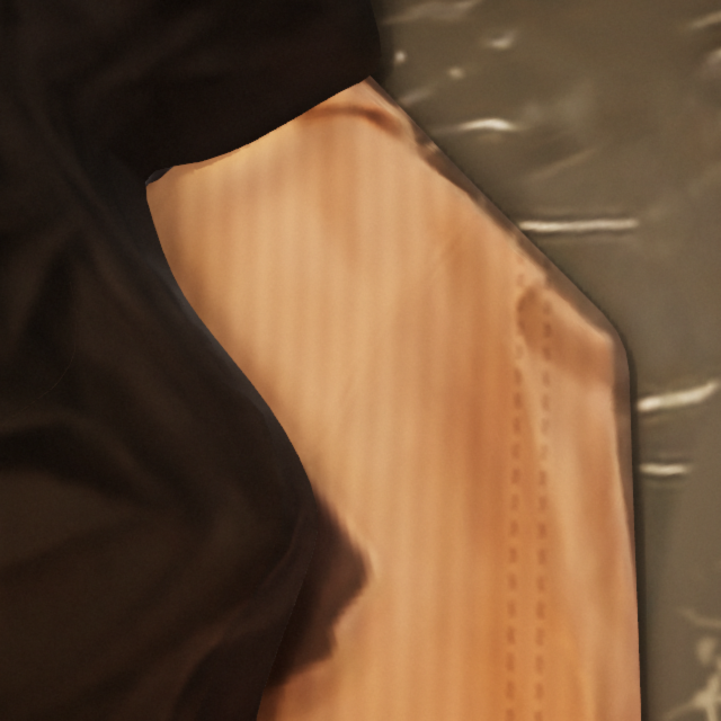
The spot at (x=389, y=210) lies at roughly 517 millimeters from the camera.
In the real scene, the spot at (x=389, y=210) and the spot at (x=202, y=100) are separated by 48 millimeters, point to point.
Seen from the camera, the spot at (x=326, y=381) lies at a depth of 497 millimeters.
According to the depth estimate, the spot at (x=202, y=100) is 504 millimeters from the camera.
